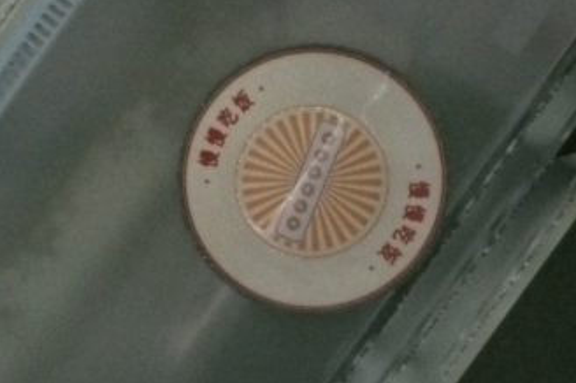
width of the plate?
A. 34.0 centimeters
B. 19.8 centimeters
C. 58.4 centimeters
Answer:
B
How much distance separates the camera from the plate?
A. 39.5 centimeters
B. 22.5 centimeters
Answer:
B
